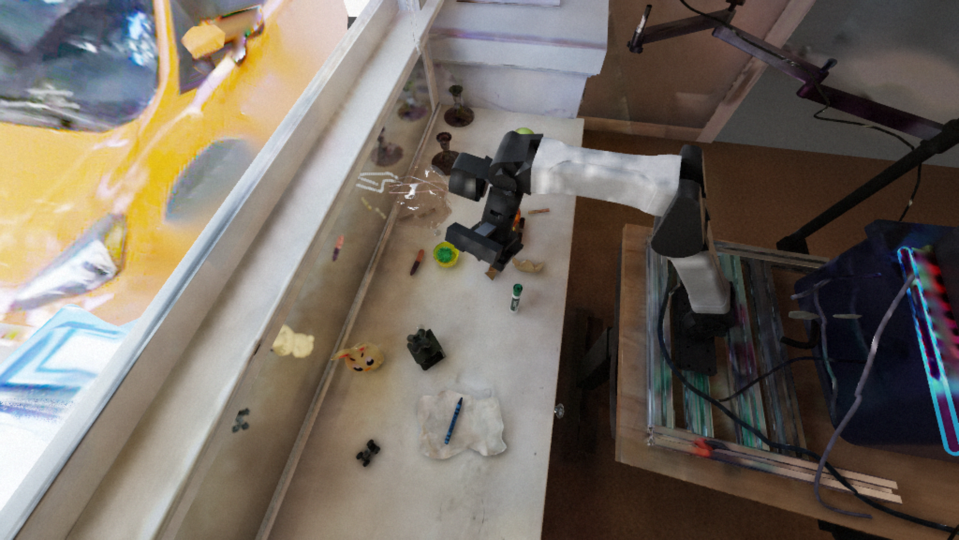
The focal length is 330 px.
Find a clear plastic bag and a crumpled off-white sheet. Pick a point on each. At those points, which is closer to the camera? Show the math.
Clear plastic bag: at (425, 186), depth ~ 73.4 cm
Crumpled off-white sheet: at (484, 417), depth ~ 58.8 cm
Comparison: 58.8 < 73.4
Answer: crumpled off-white sheet
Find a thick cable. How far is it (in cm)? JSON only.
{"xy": [759, 434], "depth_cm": 61.6}
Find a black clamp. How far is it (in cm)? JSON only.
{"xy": [431, 355], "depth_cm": 60.8}
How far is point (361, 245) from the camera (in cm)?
71.0
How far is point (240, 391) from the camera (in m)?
0.441
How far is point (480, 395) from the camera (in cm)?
64.0
